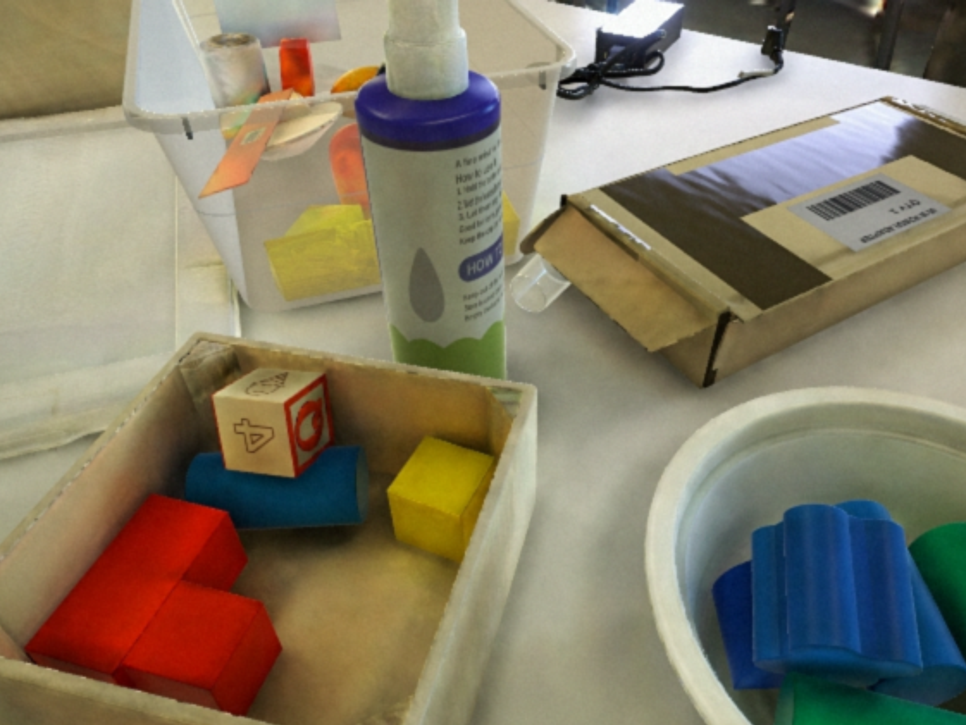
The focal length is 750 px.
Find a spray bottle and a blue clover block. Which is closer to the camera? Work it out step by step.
Spray bottle: at (434, 176), depth ≈ 25.2 cm
Blue clover block: at (803, 617), depth ≈ 19.8 cm
Compare the depths: 19.8 < 25.2
Closer: blue clover block
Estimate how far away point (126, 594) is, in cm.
23.1
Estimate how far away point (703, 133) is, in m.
0.559
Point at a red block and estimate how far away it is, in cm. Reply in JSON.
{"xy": [140, 548], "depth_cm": 24.3}
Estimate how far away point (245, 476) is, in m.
0.267
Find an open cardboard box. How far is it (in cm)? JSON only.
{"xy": [734, 217], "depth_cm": 38.0}
